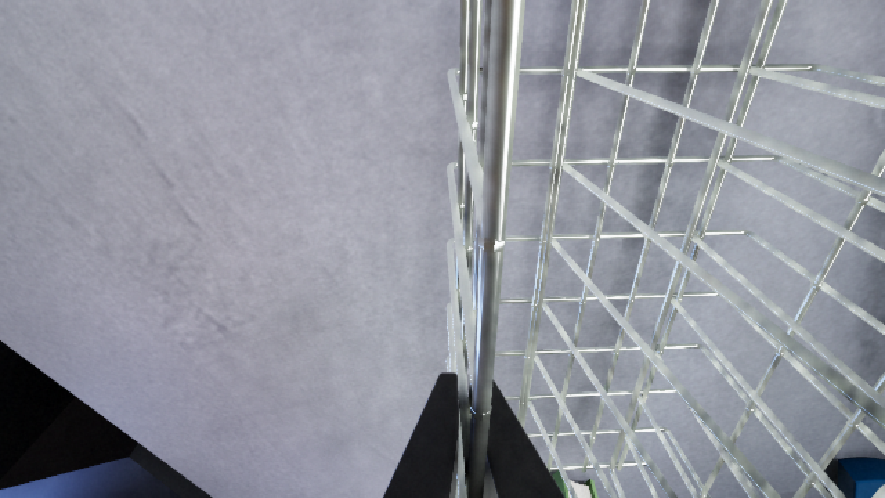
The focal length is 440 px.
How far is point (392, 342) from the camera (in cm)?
22.7
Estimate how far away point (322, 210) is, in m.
0.19
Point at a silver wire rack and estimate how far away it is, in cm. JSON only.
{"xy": [483, 313], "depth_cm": 5.4}
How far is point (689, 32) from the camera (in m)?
0.15
